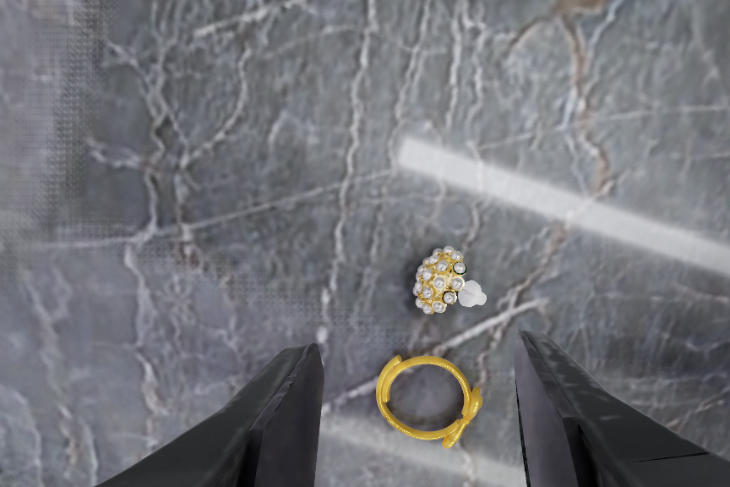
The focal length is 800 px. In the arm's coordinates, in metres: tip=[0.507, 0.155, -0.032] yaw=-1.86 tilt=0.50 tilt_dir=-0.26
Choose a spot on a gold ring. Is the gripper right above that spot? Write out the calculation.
Gold ring: at (456, 432)
Spot straight below the gripper: (411, 261)
Offset right in the picture ≈ 0.008 m
Offset up in the picture ≈ -0.040 m
Picture right, in the arm's axes = (cos(yaw), sin(yaw)) = (cos(-1.86), sin(-1.86)) = (-0.285, -0.958)
Picture up, in the arm's axes = (-sin(yaw), cos(yaw)) = (0.958, -0.285)
Move = offset right · picture right + offset up · picture up = 0.008 · (-0.285, -0.958) + (-0.040) · (0.958, -0.285) = (-0.041, 0.004) m
New position = tip + move = (0.507, 0.155) + (-0.041, 0.004) = (0.466, 0.159) m
Length of the move = √((-0.041)² + 0.004²) = 0.041 m
Lined up (within 0.02 m)? 0.041 ≥ 0.02, so no
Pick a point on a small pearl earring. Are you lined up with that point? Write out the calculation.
Small pearl earring: at (439, 270)
Spot straight below the gripper: (411, 261)
Offset right in the picture ≈ 0.006 m
Offset up in the picture ≈ 0.002 m
Picture right, in the arm's axes = (cos(yaw), sin(yaw)) = (cos(-1.86), sin(-1.86)) = (-0.285, -0.958)
Picture up, in the arm's axes = (-sin(yaw), cos(yaw)) = (0.958, -0.285)
Move = offset right · picture right + offset up · picture up = 0.006 · (-0.285, -0.958) + 0.002 · (0.958, -0.285) = (0.000, -0.006) m
New position = tip + move = (0.507, 0.155) + (0.000, -0.006) = (0.507, 0.149) m
Length of the move = √(0.000² + (-0.006)²) = 0.006 m
Lined up (within 0.02 m)? 0.006 < 0.02, so yes
